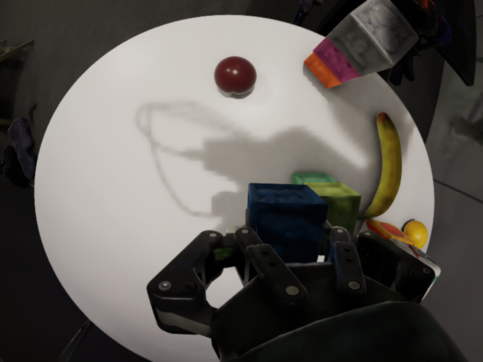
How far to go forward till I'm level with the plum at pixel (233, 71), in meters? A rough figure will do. To be level with the plum at pixel (233, 71), the gripper must still advance 0.09 meters.
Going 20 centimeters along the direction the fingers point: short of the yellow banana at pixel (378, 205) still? No.
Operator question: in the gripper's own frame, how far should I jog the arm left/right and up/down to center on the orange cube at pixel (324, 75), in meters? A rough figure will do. Aligning the claw with the orange cube at pixel (324, 75) in gripper coordinates takes 0.08 meters to the right and 0.15 meters up.
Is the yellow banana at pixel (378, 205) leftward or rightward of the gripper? With respect to the fingers, the yellow banana at pixel (378, 205) is located on the right.
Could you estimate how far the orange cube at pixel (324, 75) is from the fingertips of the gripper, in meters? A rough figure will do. The orange cube at pixel (324, 75) lies roughly 0.20 meters from the fingertips.
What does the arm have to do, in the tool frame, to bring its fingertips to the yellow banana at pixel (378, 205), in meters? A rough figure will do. The fingertips will meet the yellow banana at pixel (378, 205) after a gripper-frame move of 0.19 meters to the right, 0.04 meters down and 0.12 meters forward.
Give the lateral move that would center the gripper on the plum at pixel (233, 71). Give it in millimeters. The lateral shift required before the jaws line up with the plum at pixel (233, 71) is 43 millimeters to the left.
